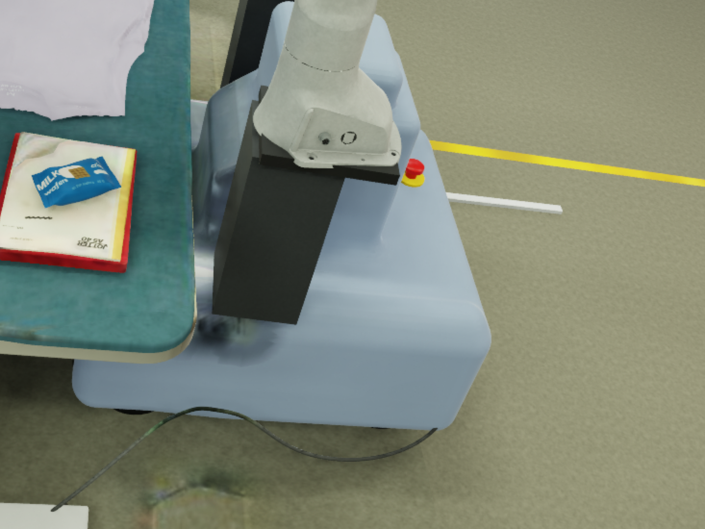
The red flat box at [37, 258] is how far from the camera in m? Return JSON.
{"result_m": 1.24}
